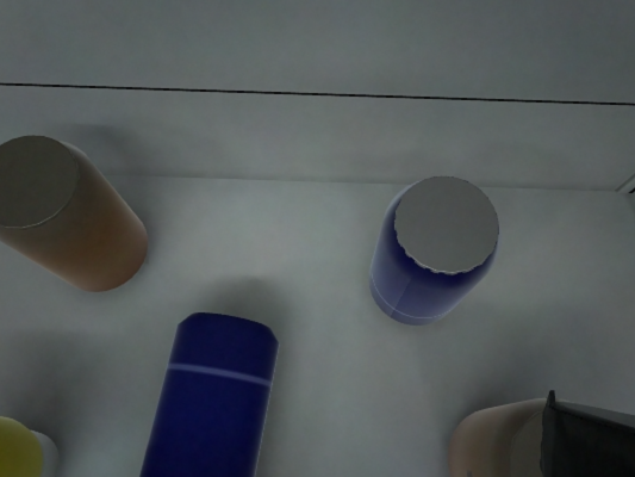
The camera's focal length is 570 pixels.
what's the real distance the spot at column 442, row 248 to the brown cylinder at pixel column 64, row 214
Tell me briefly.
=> About 8 inches, straight-line.
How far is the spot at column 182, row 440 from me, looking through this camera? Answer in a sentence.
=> Its depth is about 12 inches.
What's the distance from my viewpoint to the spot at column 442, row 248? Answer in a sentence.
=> It's 11 inches away.
